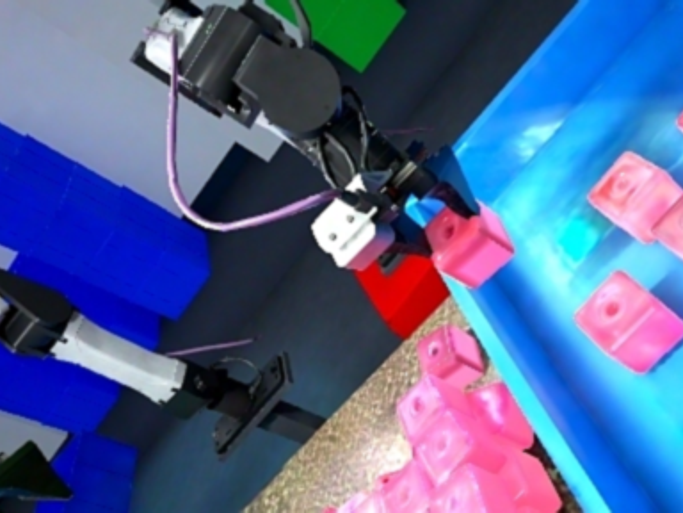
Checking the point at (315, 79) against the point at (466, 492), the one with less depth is the point at (315, 79).
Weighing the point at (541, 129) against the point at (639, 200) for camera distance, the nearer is the point at (639, 200).
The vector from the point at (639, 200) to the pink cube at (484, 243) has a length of fourteen centimetres.
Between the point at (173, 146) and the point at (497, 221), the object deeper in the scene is the point at (497, 221).
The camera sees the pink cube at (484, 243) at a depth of fifty-four centimetres.
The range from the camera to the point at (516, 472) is fifty-seven centimetres.
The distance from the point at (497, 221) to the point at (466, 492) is twenty-four centimetres.
